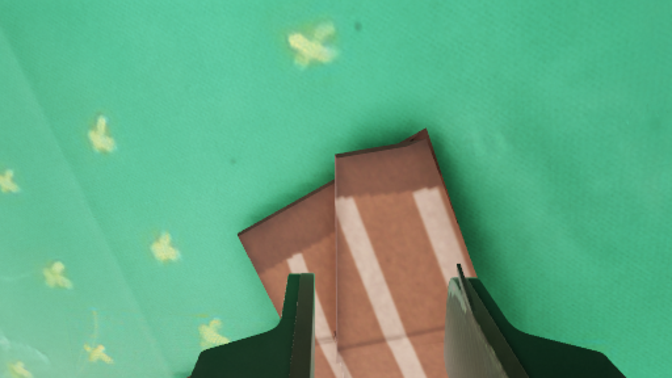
Relative to the jaws and in their own frame, the point at (390, 357) is 0.9 centimeters to the right, 4.5 centimeters down and 5.0 centimeters forward.
The picture puts the point at (293, 247) at a depth of 16.7 centimeters.
The axial distance from the jaws to the point at (360, 284) is 5.2 centimeters.
Measured left/right from the fingertips, the point at (293, 247) sits 2.5 centimeters to the left.
